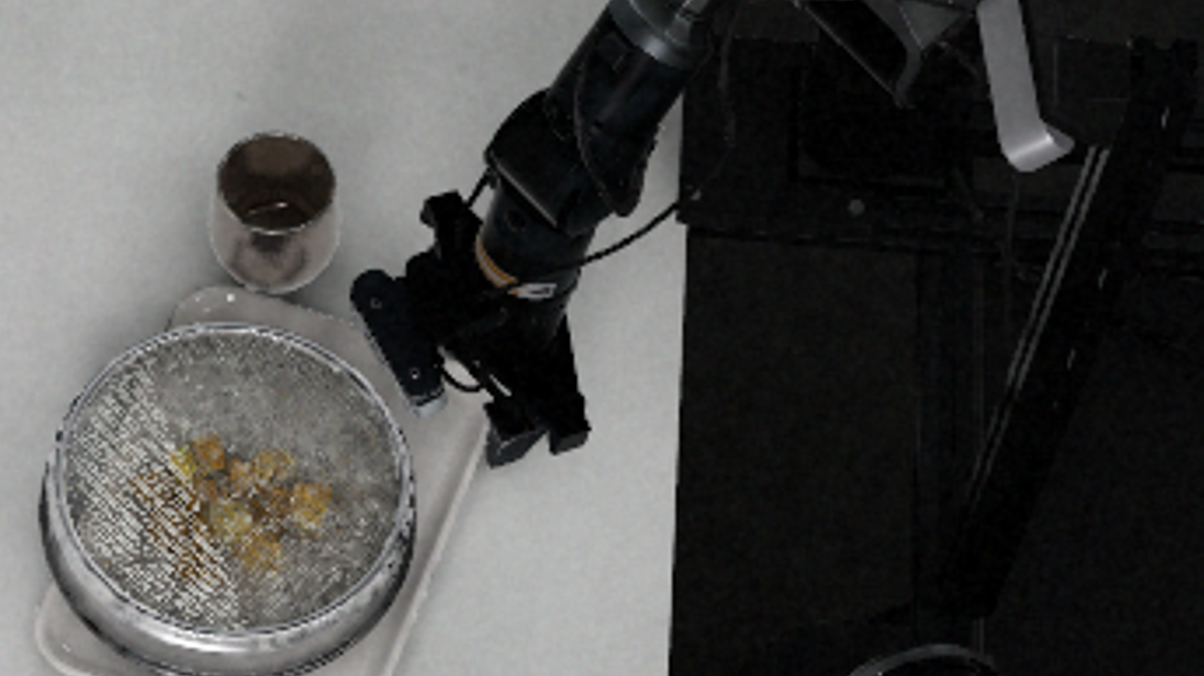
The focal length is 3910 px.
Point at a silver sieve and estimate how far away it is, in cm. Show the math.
Pixel: (215, 660)
Endpoints: (39, 504), (416, 504)
Apparent span = 416 - 39 = 377 px
Real span ~ 20.4 cm
Depth = focal length * real span / apparent span = 3910 * 20.4 / 377 = 211.6 cm
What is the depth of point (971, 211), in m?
2.26
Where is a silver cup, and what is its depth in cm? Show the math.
Pixel: (253, 211)
Endpoints: (274, 133), (274, 293)
Apparent span = 293 - 133 = 160 px
Real span ~ 9.0 cm
Depth = focal length * real span / apparent span = 3910 * 9.0 / 160 = 219.9 cm
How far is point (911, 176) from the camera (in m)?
2.26
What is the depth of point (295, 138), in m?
2.20
